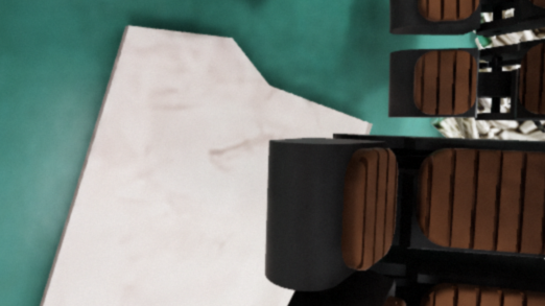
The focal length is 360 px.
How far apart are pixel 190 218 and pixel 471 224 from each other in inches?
2.66

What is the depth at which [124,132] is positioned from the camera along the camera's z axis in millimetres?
83

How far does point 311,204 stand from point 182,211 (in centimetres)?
5.8

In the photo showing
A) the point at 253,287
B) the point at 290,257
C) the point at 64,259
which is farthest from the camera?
the point at 253,287

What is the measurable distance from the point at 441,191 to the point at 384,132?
76 millimetres

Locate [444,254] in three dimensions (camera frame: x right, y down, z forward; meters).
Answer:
(0.036, 0.021, 0.074)

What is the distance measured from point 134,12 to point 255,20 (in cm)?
3.1

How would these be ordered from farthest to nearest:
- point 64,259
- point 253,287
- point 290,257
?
point 253,287, point 64,259, point 290,257

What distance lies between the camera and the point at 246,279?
11.4cm

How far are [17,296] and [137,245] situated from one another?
27 mm

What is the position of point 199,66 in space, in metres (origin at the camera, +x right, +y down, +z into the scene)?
(-0.018, -0.021, 0.087)

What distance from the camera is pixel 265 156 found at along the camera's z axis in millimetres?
105

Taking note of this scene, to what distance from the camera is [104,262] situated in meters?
0.089

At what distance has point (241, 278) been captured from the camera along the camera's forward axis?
0.112m

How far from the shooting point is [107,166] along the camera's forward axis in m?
0.083

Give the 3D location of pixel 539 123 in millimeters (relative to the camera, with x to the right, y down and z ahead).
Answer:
(122, -13, 159)

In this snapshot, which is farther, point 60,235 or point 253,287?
point 253,287

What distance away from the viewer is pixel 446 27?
9.9 cm

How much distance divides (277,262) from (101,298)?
0.064 metres

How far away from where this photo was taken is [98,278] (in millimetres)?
89

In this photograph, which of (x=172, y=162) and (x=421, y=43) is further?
(x=421, y=43)

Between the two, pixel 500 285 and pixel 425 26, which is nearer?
pixel 500 285

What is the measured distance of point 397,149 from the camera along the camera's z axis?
0.246 feet
